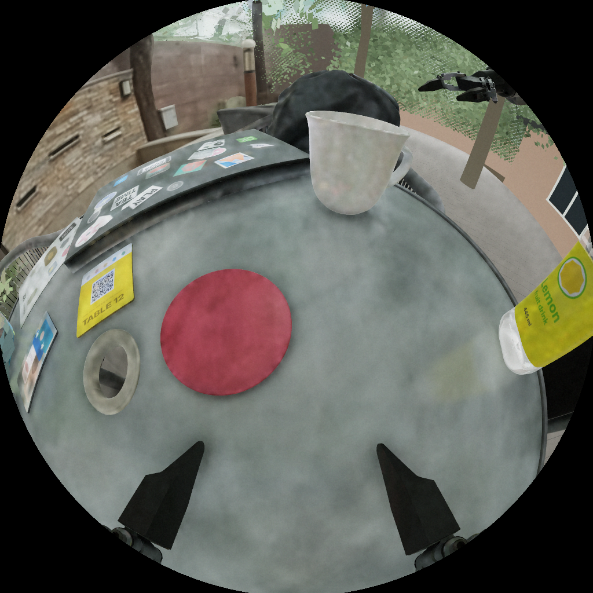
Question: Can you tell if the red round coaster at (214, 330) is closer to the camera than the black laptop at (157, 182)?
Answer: Yep

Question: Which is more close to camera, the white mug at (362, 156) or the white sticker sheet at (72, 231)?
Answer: The white mug is closer.

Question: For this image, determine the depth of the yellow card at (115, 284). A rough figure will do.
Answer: Close to 14 centimeters.

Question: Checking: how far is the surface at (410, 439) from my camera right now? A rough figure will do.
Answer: Depth: 9 centimeters.

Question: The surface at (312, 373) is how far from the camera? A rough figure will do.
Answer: The surface at (312, 373) sits about 11 centimeters away.

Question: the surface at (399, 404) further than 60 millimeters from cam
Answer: Yep

